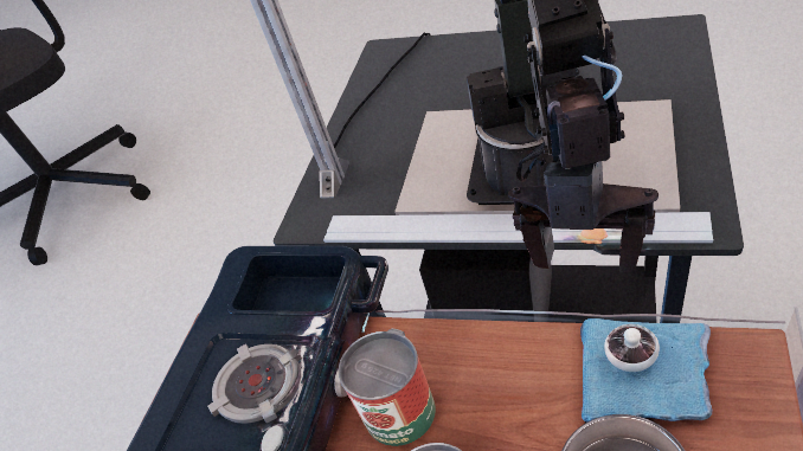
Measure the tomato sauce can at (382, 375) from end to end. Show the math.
Physical span ≈ 10.2 cm
Edges: (363, 336), (415, 440)
Span in the image = √((415 - 363)² + (440 - 336)²) = 116 px
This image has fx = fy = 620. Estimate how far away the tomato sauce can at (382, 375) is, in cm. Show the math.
Distance from the camera = focal length · physical span / span in the image = 620 · 10.2 / 116 = 54.5 cm
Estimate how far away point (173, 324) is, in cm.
169.9
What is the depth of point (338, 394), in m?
0.562
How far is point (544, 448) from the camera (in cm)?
52.1
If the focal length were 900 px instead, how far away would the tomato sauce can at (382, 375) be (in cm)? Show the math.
Distance from the camera = focal length · physical span / span in the image = 900 · 10.2 / 116 = 79.1 cm
